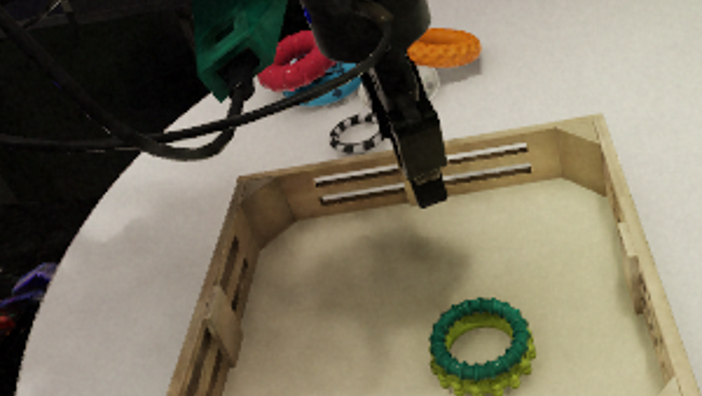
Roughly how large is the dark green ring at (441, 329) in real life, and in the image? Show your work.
True size ≈ 6.1 cm
Opposite edges: (431, 347), (528, 331)
Size in pixels = √((528 − 431)² + (347 − 331)²) = 98 px
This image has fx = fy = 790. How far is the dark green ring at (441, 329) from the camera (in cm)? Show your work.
Depth = focal length × true size / size in pixels = 790 × 6.1 / 98 = 49.2 cm
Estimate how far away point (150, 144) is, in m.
0.303
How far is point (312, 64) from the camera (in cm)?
81.4
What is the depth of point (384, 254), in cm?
61.4
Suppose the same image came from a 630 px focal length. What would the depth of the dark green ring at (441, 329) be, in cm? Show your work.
Depth = focal length × true size / size in pixels = 630 × 6.1 / 98 = 39.2 cm
